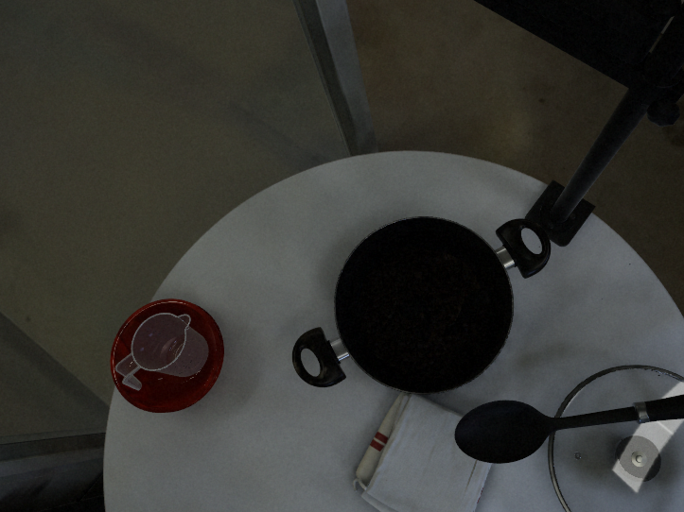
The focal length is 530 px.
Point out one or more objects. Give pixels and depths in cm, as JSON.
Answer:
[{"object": "black pot", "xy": [350, 318], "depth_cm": 81.6}, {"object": "black spoon", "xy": [499, 423], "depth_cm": 64.7}, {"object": "clear plastic container", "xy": [163, 340], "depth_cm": 82.6}, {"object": "white folded towel", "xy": [402, 473], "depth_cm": 73.9}]

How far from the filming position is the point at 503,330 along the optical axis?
0.74 metres

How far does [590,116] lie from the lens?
5.284 ft

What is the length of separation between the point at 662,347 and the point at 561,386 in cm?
15.9

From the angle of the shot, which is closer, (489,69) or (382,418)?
(382,418)

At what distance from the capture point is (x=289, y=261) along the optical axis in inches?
34.38

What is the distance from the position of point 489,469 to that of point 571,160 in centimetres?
114.7

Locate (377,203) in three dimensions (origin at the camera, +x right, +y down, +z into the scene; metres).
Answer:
(0.058, -0.085, 0.875)

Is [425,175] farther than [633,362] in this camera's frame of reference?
Yes

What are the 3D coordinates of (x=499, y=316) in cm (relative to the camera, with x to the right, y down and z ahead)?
(23.4, 9.1, 77.7)

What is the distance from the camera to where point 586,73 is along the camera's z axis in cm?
164.9

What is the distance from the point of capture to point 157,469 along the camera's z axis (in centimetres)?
82.1

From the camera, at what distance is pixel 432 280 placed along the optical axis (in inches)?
32.17

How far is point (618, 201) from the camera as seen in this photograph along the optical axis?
153.1 centimetres

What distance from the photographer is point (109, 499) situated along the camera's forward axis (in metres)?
0.82

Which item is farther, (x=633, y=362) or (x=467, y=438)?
(x=633, y=362)

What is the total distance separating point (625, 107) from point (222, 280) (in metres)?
0.63

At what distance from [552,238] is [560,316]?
0.12m
